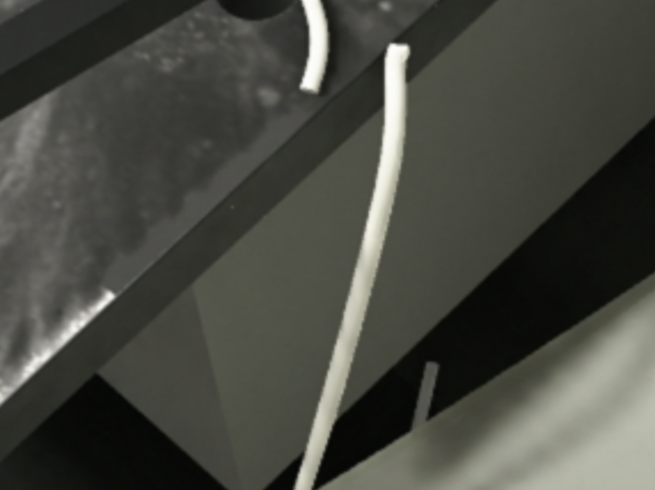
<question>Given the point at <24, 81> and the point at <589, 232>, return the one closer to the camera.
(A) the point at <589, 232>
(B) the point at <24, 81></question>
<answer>B</answer>
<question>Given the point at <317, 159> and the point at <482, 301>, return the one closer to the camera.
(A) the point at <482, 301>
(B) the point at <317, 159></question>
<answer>B</answer>
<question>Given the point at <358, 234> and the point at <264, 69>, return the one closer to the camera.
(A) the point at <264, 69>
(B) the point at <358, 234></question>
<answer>A</answer>
